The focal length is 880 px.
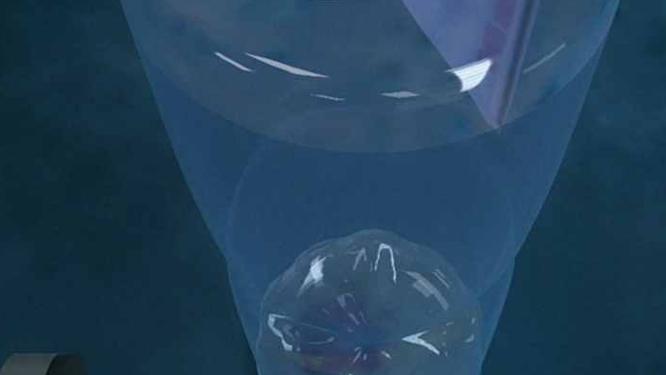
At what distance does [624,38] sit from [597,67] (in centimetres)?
1.5

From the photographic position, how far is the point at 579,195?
24.3 cm

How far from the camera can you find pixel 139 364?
8.84 inches

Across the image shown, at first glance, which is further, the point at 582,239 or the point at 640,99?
the point at 640,99

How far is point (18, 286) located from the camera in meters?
0.24

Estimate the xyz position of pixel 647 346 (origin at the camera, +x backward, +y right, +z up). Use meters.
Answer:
(-0.221, 0.081, -0.041)

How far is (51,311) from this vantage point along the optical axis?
0.23 meters

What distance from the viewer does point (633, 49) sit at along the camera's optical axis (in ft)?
0.88

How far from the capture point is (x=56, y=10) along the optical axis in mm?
281

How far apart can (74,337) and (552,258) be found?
4.98 inches

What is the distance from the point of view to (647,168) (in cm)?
24.6

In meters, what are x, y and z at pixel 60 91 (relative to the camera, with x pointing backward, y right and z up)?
(-0.266, -0.081, 0.028)

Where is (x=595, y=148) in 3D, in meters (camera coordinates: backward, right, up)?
(-0.250, 0.076, 0.011)

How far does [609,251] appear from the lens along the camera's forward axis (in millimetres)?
234

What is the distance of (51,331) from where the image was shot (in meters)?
0.23

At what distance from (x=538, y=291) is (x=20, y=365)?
0.16 metres

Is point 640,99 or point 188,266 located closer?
point 188,266

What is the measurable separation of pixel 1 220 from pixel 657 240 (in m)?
0.18

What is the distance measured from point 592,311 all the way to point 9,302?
152mm
